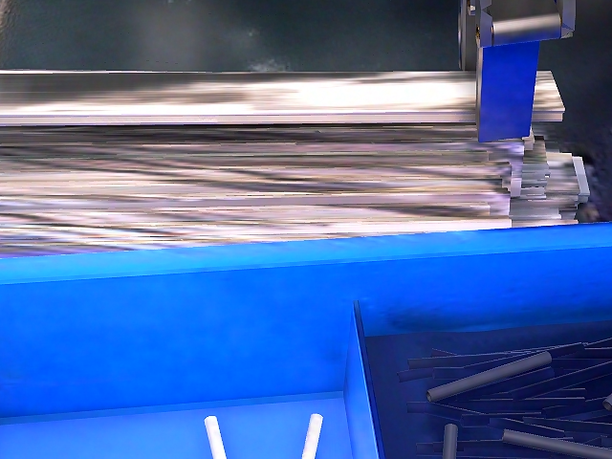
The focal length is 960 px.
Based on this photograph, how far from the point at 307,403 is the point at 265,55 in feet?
0.768

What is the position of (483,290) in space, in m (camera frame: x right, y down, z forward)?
(0.064, 0.022, 0.347)

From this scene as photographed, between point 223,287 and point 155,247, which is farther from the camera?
point 155,247

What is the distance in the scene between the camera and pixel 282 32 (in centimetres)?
56.5

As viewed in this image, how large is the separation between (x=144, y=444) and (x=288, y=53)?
260 millimetres

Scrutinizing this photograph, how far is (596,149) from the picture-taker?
1.651ft

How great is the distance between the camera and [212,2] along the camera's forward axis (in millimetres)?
583

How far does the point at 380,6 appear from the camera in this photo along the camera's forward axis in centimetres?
58.4

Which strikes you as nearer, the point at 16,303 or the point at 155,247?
the point at 16,303

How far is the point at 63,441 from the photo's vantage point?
0.375m

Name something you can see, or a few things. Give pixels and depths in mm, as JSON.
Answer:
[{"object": "long thin strips", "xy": [271, 198], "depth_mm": 400}, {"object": "white strip", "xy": [96, 101], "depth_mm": 387}]

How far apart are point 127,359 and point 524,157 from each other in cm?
21.6

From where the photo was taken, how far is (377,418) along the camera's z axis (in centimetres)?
31.2

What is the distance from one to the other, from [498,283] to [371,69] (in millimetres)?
229

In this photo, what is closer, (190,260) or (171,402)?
(190,260)

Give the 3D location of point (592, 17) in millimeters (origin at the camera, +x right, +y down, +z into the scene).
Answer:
(174, -129, 582)

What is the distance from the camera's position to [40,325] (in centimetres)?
33.8

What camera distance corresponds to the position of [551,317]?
365mm
